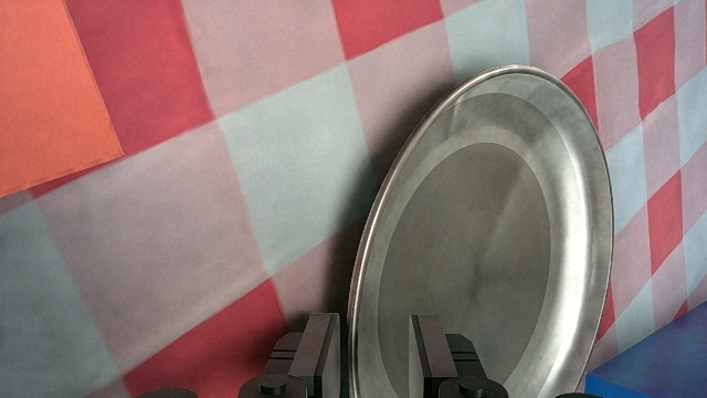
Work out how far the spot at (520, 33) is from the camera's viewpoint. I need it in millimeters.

The spot at (520, 33) lies at roughly 207mm from the camera.

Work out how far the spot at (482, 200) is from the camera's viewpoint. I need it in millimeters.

The spot at (482, 200) lies at roughly 203mm from the camera.

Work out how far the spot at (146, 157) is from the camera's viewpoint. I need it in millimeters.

The spot at (146, 157) lies at roughly 124mm from the camera.

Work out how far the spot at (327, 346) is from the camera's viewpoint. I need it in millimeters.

The spot at (327, 346) lies at roughly 132mm from the camera.

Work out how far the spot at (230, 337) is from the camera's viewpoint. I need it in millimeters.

The spot at (230, 337) lies at roughly 145mm from the camera.

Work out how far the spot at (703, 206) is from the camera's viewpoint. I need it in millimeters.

The spot at (703, 206) lies at roughly 348mm from the camera.

